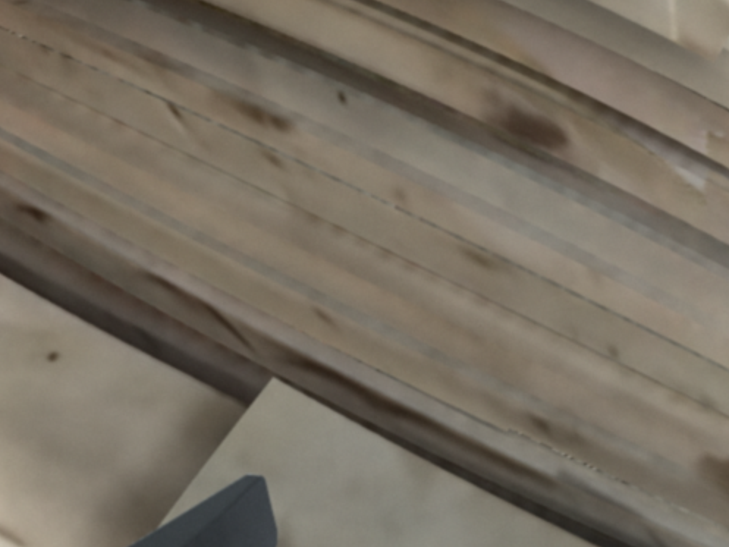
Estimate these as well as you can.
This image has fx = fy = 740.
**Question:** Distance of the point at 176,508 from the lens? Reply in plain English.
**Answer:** 22.6 cm from the camera.

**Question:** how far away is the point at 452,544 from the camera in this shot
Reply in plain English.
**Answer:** Somewhere near 23.4 cm.

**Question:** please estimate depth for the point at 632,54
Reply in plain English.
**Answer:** 22.0 cm or so.

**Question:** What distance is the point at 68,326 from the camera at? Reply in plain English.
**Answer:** It's 29.2 cm away.

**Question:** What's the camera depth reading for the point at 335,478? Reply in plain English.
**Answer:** I'd say 24.4 cm.

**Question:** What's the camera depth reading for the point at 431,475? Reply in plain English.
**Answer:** Around 25.1 cm.

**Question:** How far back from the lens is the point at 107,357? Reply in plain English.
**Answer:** Maybe 28.6 cm.

